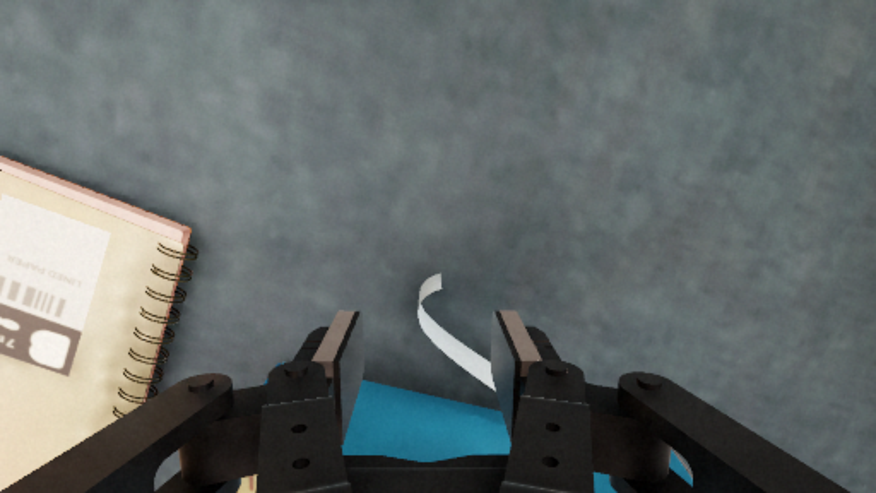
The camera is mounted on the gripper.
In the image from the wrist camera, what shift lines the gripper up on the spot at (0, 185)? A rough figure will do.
left: 6 inches, then up: 2 inches
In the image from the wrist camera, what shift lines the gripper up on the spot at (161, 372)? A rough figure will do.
left: 4 inches, then down: 1 inch
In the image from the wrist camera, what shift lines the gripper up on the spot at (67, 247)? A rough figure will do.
left: 5 inches, then up: 1 inch
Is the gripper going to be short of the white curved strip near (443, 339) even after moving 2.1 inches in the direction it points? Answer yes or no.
no
